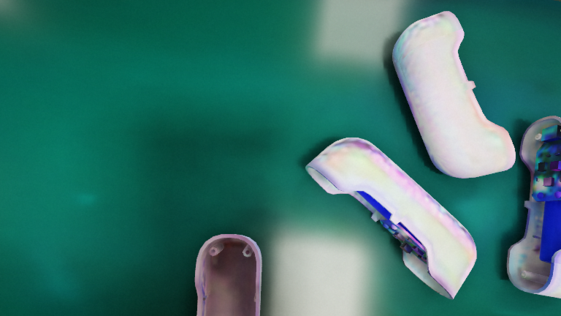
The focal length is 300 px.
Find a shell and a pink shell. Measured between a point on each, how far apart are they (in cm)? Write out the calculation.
Shell: at (440, 75), depth ≈ 15.0 cm
Pink shell: at (239, 281), depth ≈ 15.2 cm
Offset across the image ≈ 14.6 cm
Depth offset = 15.2 - 15.0 = 0.2 cm
Total distance = sqrt(offset across the image^2 + depth offset^2) = sqrt(14.6^2 + 0.2^2) = 14.6 cm
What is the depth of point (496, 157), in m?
0.145
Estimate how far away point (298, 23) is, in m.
0.181
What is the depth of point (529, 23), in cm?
19.0
